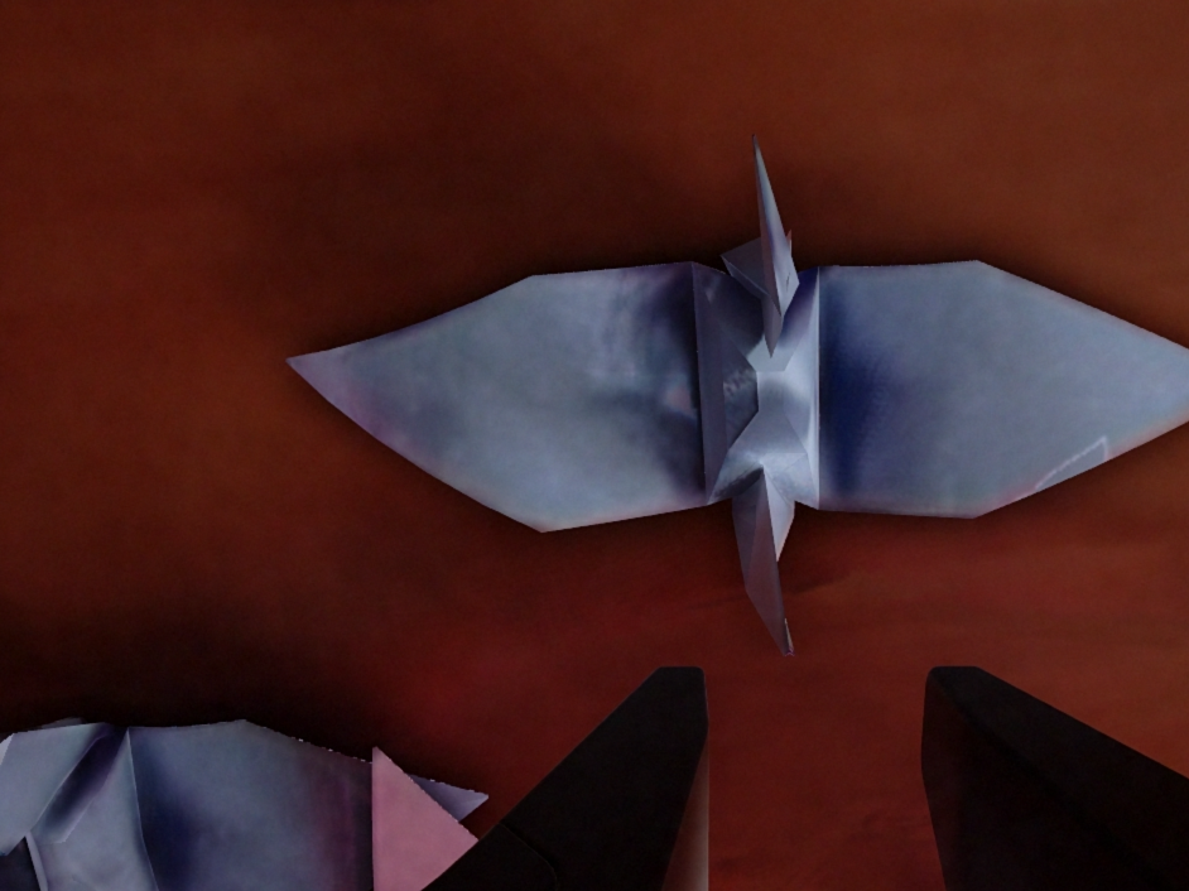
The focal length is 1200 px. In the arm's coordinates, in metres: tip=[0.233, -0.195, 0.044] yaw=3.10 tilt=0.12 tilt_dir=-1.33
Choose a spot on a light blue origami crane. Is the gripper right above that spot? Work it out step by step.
Light blue origami crane: at (958, 380)
Going straight down, the gripper lands at: (776, 550)
Offset right in the image ≈ 0.024 m
Offset up in the image ≈ 0.023 m
Image right, in the arm's axes = (cos(yaw), sin(yaw)) = (cos(3.10), sin(3.10)) = (-0.999, 0.042)
Image up, in the arm's axes = (-sin(yaw), cos(yaw)) = (-0.042, -0.999)
Move = offset right × image right + offset up × image up = 0.024 × (-0.999, 0.042) + 0.023 × (-0.042, -0.999) = (-0.025, -0.022) m
New position = tip + move = (0.233, -0.195) + (-0.025, -0.022) = (0.208, -0.217) m
Distance to move = √((-0.025)² + (-0.022)²) = 0.033 m
Lined up (within 0.02 m)? 0.033 ≥ 0.02, so no
